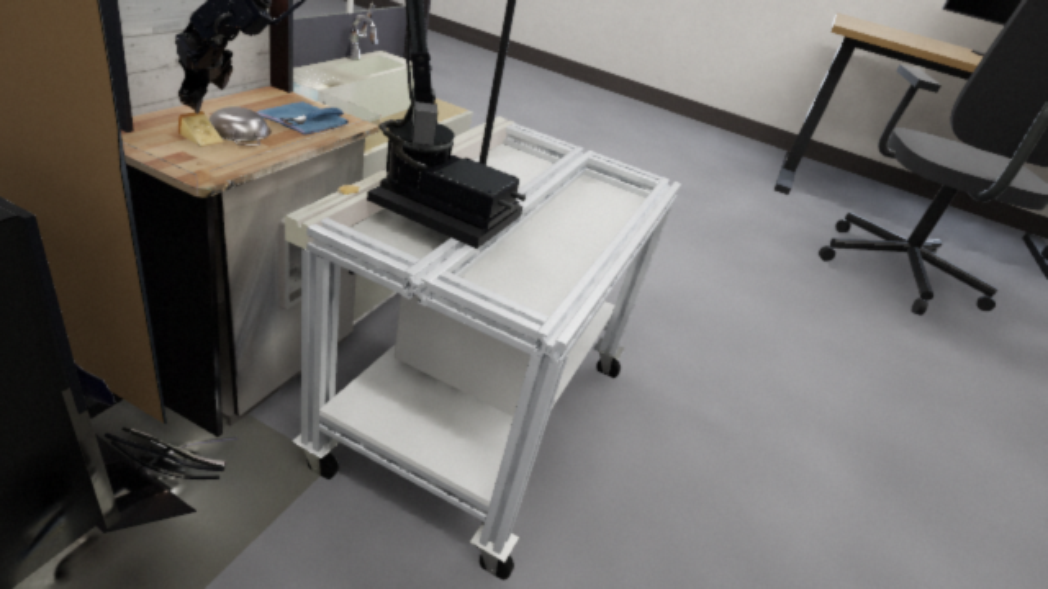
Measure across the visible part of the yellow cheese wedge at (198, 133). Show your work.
Real size ≈ 5.9 cm
Opposite edges: (184, 112), (207, 145)
Apparent size = √((207 - 184)² + (145 - 112)²) = 40 px
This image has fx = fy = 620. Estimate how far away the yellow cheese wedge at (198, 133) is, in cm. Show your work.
Distance = focal length × real size / apparent size = 620 × 5.9 / 40 = 91.5 cm
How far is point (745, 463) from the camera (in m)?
1.33
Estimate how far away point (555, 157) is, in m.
1.28
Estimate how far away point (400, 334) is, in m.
1.09
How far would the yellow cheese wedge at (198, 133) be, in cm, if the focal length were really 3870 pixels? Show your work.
Distance = focal length × real size / apparent size = 3870 × 5.9 / 40 = 570.8 cm
